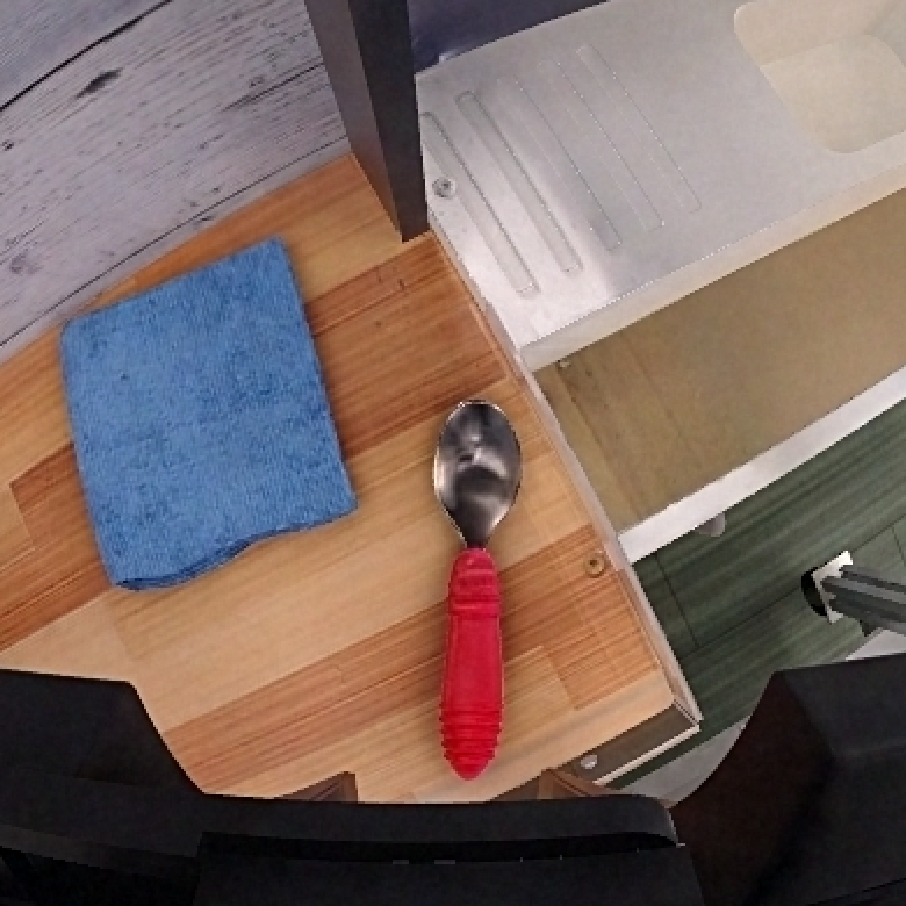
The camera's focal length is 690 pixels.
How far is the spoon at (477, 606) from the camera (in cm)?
24.4
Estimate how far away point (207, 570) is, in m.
0.247
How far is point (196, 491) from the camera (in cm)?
24.4
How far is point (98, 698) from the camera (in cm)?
4.8
